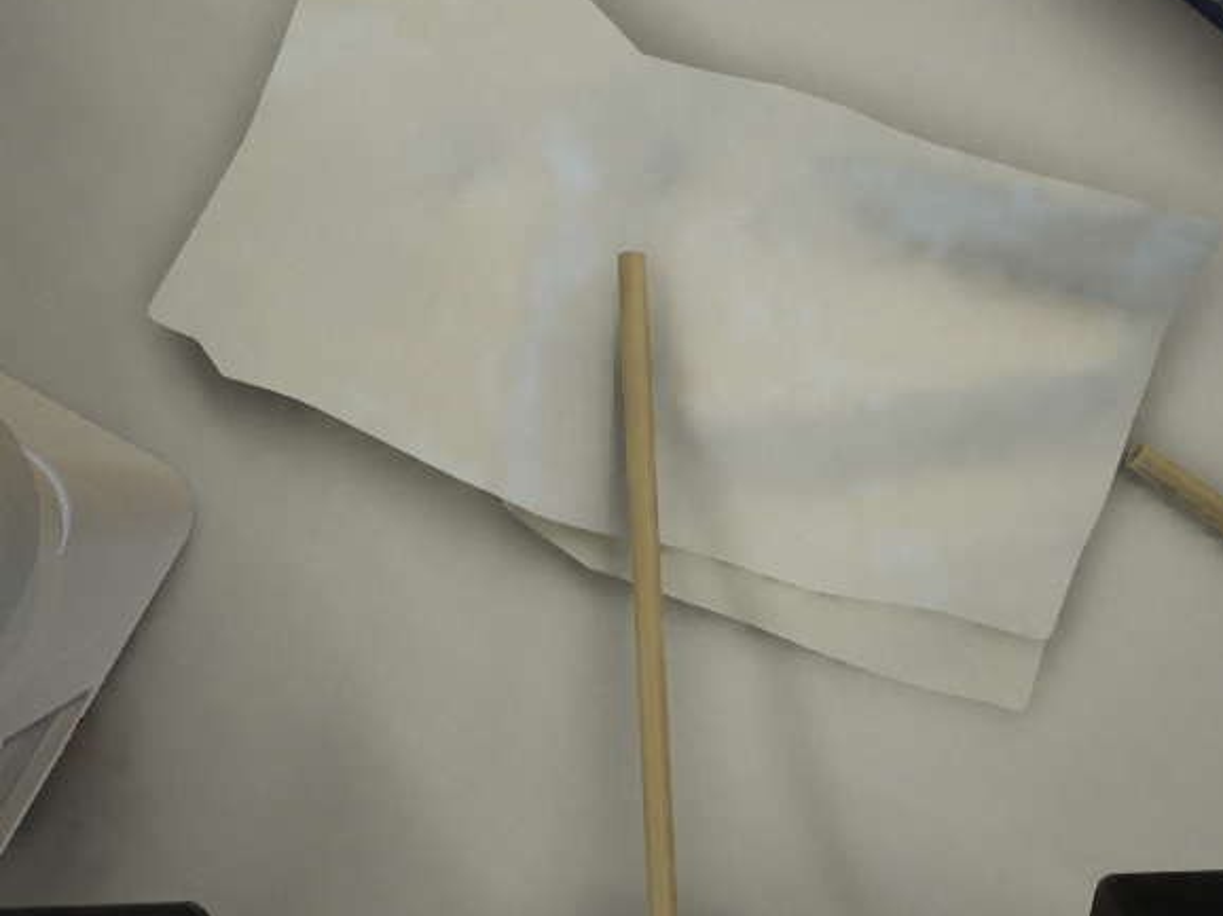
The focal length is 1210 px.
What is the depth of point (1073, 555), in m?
0.23
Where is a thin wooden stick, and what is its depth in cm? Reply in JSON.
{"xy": [665, 898], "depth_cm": 19.8}
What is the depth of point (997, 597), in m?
0.23
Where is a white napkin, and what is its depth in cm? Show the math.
Location: (815, 246)
Opposite edges: (249, 127), (1112, 481)
Size in the image = √((1112 − 249)² + (481 − 127)²) = 933 px
Actual size ≈ 17.5 cm
Distance = focal length × actual size / size in the image = 1210 × 17.5 / 933 = 22.7 cm
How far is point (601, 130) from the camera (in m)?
0.22
